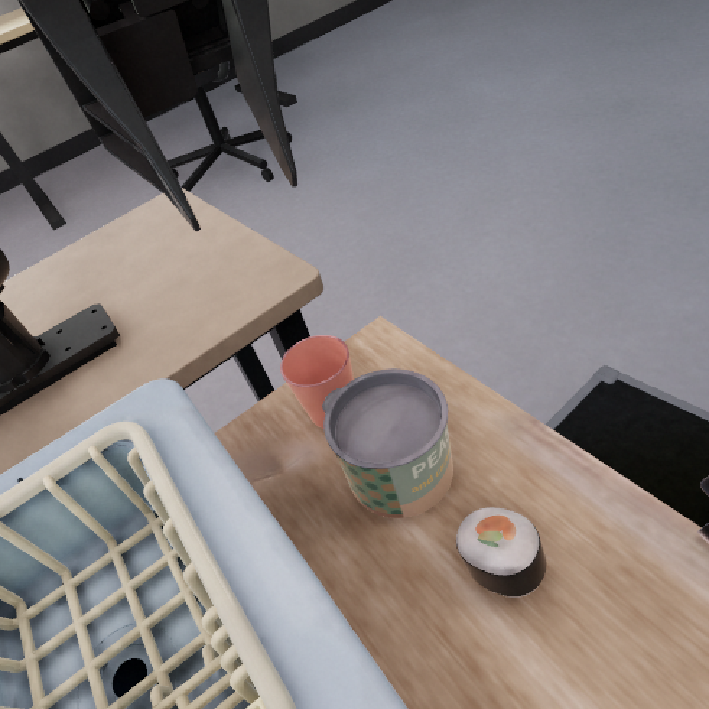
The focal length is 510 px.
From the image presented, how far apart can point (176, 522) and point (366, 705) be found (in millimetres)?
103

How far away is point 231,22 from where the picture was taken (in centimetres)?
25.4

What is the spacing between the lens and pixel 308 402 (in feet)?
1.039

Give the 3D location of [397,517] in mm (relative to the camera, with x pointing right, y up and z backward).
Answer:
(24, -93, -284)

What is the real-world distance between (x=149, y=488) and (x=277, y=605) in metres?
0.085

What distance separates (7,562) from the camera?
257mm

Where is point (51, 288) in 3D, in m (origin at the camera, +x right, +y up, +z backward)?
(-0.382, 0.082, -0.640)

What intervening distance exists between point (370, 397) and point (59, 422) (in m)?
0.324

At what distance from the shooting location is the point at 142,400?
0.912ft

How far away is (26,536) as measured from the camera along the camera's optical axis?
258 millimetres

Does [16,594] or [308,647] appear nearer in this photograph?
[308,647]

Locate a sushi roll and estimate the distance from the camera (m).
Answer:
[494, 552], 0.227 m

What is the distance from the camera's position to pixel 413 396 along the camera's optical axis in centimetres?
28.6

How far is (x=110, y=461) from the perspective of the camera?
10.47 inches

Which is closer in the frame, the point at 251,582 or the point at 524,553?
the point at 251,582

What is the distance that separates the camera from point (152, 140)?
0.794ft

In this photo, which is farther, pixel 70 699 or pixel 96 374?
pixel 96 374
